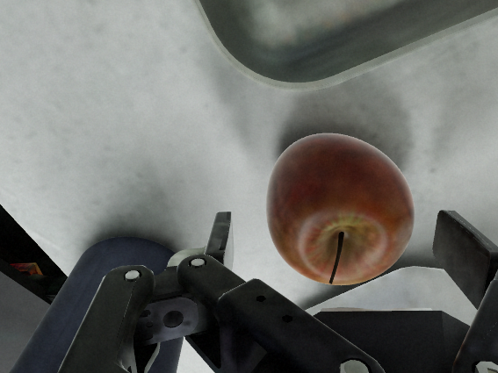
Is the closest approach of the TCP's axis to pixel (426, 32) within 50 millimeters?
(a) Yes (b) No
b
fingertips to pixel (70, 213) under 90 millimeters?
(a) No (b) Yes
a
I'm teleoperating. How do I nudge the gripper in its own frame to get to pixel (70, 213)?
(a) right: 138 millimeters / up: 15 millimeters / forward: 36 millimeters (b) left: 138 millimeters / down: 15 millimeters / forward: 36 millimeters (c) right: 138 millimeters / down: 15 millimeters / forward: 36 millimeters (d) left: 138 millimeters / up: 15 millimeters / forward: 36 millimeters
b
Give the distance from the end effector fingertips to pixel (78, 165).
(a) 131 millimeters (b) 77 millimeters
a
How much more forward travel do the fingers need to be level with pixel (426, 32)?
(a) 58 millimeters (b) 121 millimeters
a
